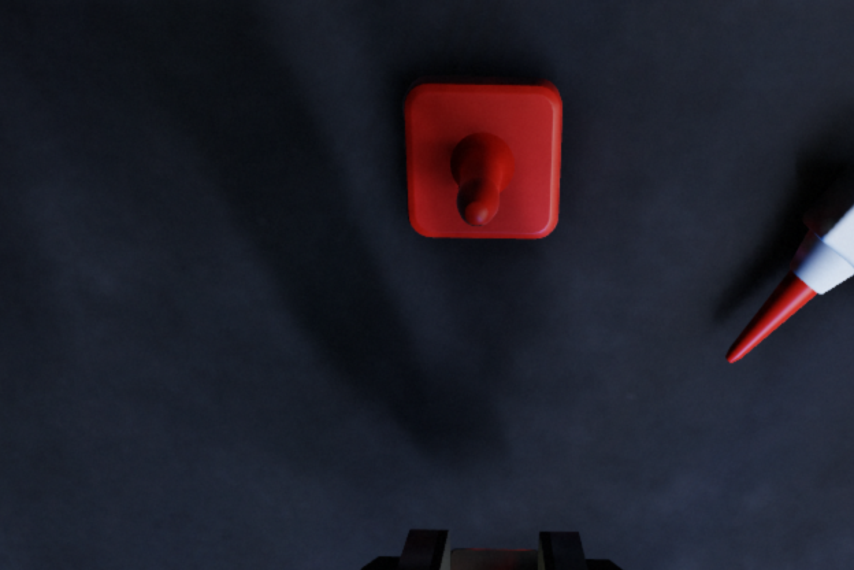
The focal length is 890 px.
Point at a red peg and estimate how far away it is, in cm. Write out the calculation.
Position in the image: (457, 145)
Endpoints: (482, 76), (482, 238)
Span in the image = 238 - 76 = 162 px
True span ≈ 2.6 cm
Depth = focal length × true span / span in the image = 890 × 2.6 / 162 = 14.3 cm
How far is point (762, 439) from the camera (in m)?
0.179
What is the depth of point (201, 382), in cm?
17.2
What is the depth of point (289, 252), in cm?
16.0
